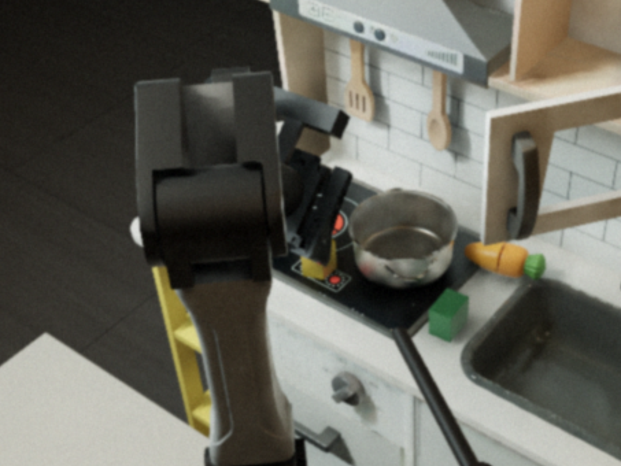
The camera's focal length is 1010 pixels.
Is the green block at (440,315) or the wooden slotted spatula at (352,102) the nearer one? The green block
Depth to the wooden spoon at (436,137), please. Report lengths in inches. Approximately 46.1 in
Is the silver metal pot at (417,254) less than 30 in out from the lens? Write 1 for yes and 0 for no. 0
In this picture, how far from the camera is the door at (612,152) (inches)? Approximately 29.9 in
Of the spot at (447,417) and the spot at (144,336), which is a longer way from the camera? The spot at (144,336)
